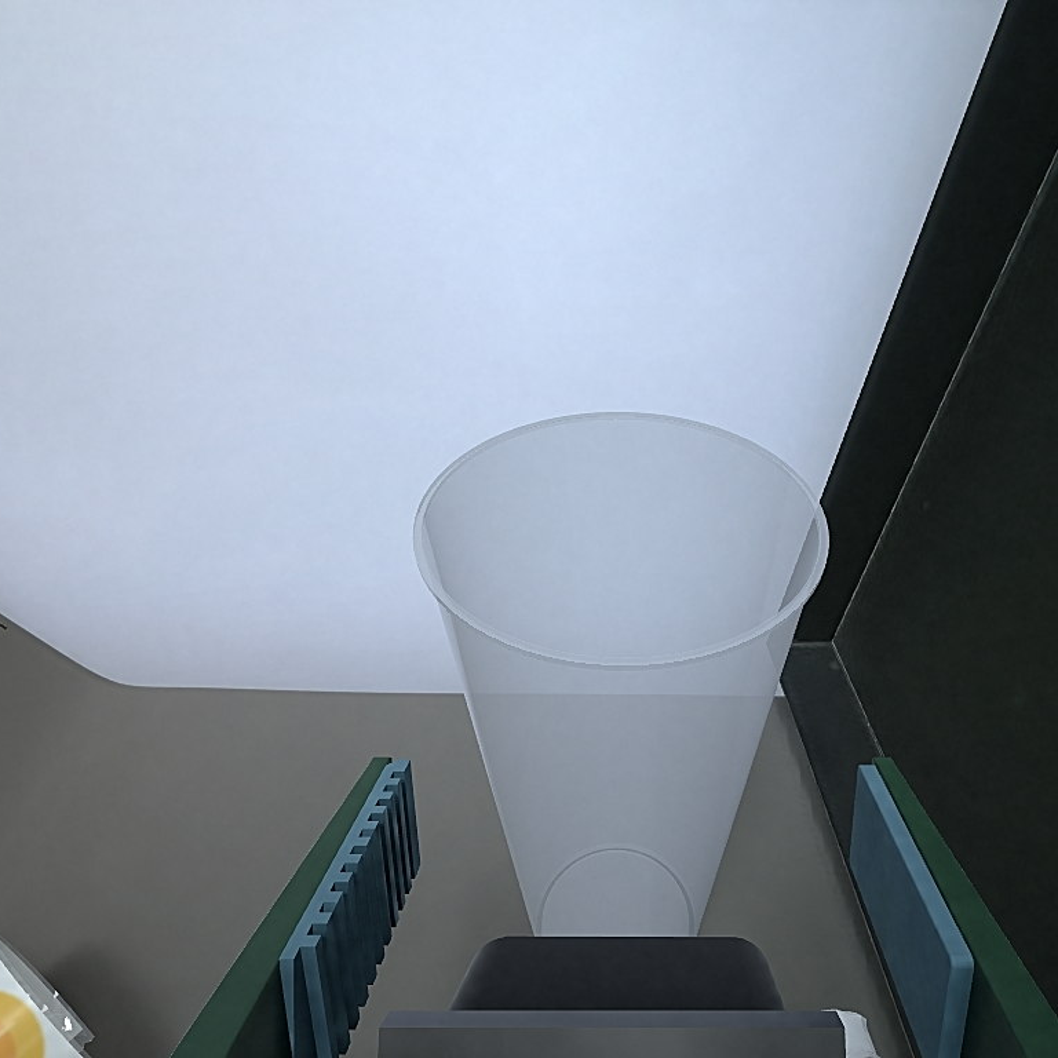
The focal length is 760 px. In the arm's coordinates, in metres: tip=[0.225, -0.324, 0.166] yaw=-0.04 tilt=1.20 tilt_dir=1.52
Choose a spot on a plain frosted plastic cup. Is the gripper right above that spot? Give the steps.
Plain frosted plastic cup: at (569, 633)
Spot straight below the gripper: (623, 1055)
Offset right in the image: about -0.019 m
Offset up in the image: about 0.069 m
Image right, in the arm's axes = (cos(yaw), sin(yaw)) = (cos(-0.04), sin(-0.04)) = (0.999, -0.040)
Image up, in the arm's axes = (-sin(yaw), cos(yaw)) = (0.040, 0.999)
Move = offset right * image right + offset up * image up = -0.019 * (0.999, -0.040) + 0.069 * (0.040, 0.999) = (-0.016, 0.070) m
Goal = tip + move = (0.225, -0.324) + (-0.016, 0.070) = (0.209, -0.254) m
Length of the move = sqrt((-0.016)^2 + 0.070^2) = 0.072 m
Lined up (within 0.02 m)? 0.072 >= 0.02, so no
